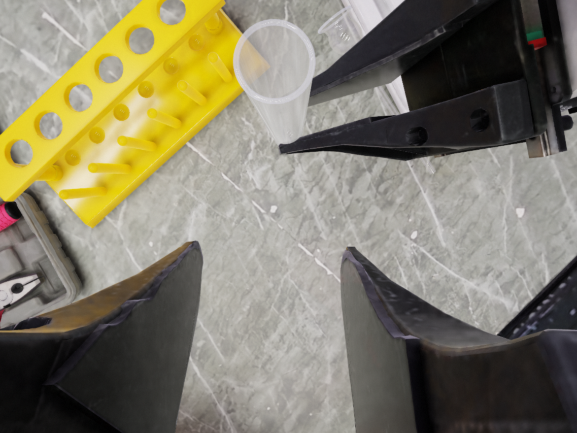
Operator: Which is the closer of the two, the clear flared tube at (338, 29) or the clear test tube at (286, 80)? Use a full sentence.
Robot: Checking the clear flared tube at (338, 29) against the clear test tube at (286, 80), the one with less depth is the clear test tube.
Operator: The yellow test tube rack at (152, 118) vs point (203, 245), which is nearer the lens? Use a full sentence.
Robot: The yellow test tube rack at (152, 118) and point (203, 245) differ in depth, and the closer of them is the yellow test tube rack at (152, 118).
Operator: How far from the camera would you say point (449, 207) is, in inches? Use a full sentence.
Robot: The camera is separated from point (449, 207) by 16.2 inches.
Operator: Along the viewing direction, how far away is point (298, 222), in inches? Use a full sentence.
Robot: The camera sees point (298, 222) at a depth of 16.4 inches.
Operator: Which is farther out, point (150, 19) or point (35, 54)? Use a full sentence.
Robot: Between point (150, 19) and point (35, 54), the one lying at greater depth is point (35, 54).
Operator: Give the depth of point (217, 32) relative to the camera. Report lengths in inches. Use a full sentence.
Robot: The camera depth at point (217, 32) is 15.2 inches.
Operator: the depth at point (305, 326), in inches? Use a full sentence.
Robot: Looking through the camera, point (305, 326) is about 16.8 inches away.
